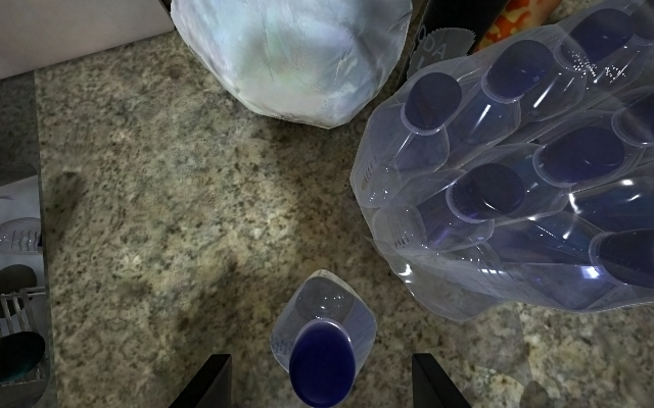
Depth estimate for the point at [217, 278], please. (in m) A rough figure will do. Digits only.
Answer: 0.27
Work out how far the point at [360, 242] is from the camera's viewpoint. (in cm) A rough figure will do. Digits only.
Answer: 29
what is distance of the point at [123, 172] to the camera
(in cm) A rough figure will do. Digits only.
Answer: 31
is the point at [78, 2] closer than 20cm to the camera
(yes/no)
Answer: No
